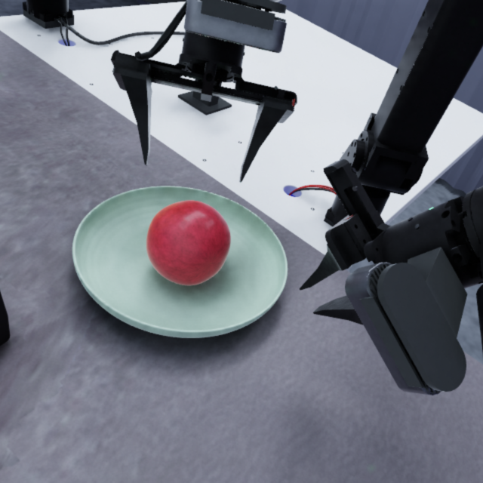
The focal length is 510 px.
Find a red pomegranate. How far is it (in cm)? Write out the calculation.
Position in the image: (172, 244)
Endpoints: (150, 223), (225, 261)
Size in pixels = sqrt((225 - 150)**2 + (261 - 223)**2) = 84 px
Actual size ~ 7.5 cm
Depth = focal length * actual size / size in pixels = 510 * 7.5 / 84 = 45.5 cm
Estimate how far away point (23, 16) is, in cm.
83.3
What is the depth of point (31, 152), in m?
0.58
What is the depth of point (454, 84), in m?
0.47
